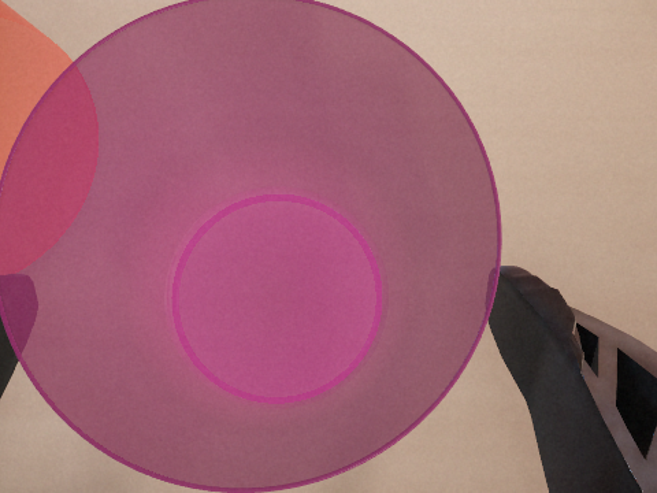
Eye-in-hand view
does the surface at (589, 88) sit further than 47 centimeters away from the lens Nope
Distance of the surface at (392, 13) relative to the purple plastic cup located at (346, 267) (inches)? 2.8 inches
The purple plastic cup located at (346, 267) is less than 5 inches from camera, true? Nope
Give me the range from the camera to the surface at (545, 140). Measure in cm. 21.0 centimeters
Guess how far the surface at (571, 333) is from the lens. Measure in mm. 115 millimeters
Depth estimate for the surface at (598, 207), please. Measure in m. 0.206 meters
